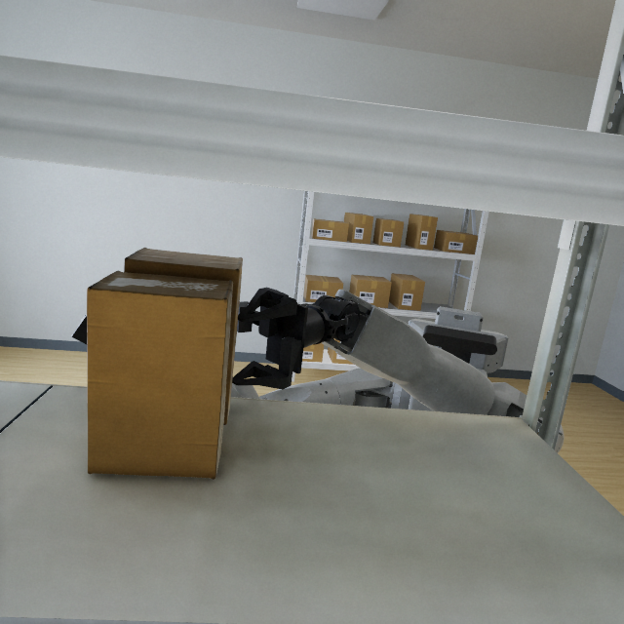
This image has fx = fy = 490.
- From where the camera sits, does the spot at pixel (489,456) lie nearer than the brown cardboard parcel near (168,430)? True or false?
- False
- What distance separates the spot at pixel (217,287) from the camera, in cm?
- Approx. 52.7 cm
- What distance is the spot at pixel (591,288) from the camera at, in cm?
- Approx. 69.6 cm
- From this vantage point, how far off is the spot at pixel (436,457), in cm?
- Approx. 62.1 cm
- What's the camera depth reading for the spot at pixel (83,535), in cm?
- Approx. 42.4 cm
